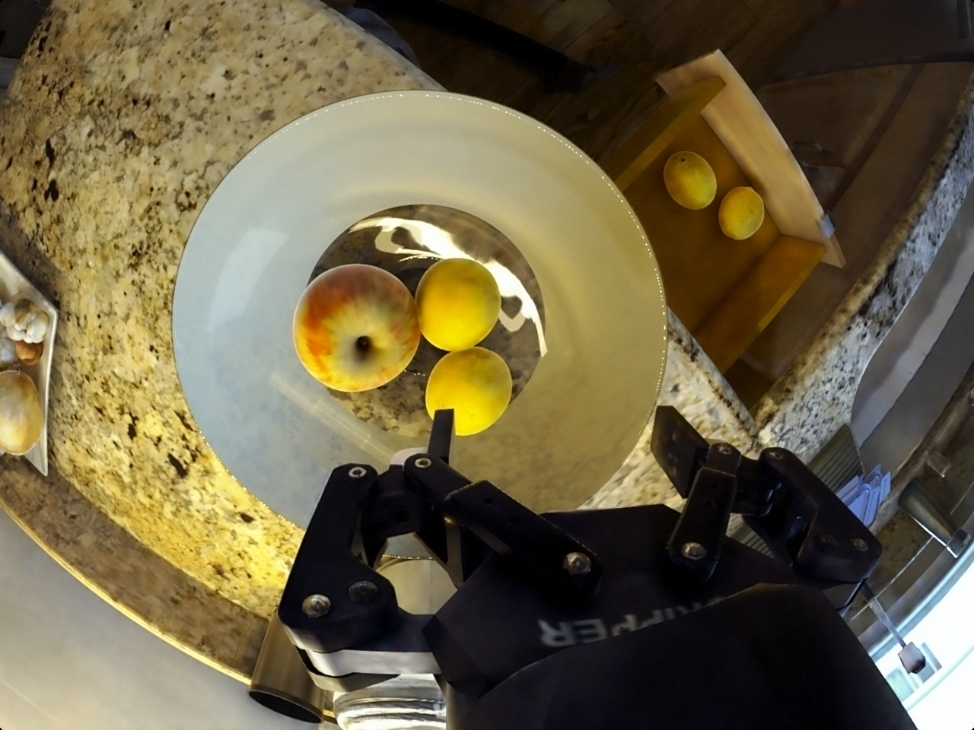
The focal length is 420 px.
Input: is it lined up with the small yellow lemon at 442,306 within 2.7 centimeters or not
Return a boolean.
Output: false
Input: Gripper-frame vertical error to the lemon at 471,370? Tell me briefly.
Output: Move 1.2 centimeters down.
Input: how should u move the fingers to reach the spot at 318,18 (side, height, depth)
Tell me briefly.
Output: 14.7 centimeters left, 24.7 centimeters up and 12.5 centimeters forward.
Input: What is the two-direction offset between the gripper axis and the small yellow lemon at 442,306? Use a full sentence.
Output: It's 5.2 centimeters left and 3.1 centimeters up in the gripper's frame.
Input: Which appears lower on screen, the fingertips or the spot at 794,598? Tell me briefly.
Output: The spot at 794,598 is lower in the picture.
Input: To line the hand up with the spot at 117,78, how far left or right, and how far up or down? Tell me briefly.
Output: That's 34.3 centimeters left and 24.8 centimeters up.
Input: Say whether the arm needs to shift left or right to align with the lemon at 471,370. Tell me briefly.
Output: Hmm, left.
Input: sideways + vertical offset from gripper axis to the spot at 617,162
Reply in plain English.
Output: Needs 11.5 centimeters right and 15.5 centimeters up to point at the spot at 617,162.
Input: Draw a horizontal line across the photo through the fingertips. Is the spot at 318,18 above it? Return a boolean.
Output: True.
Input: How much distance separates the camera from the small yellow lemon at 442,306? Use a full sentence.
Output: The camera is 24.9 centimeters from the small yellow lemon at 442,306.
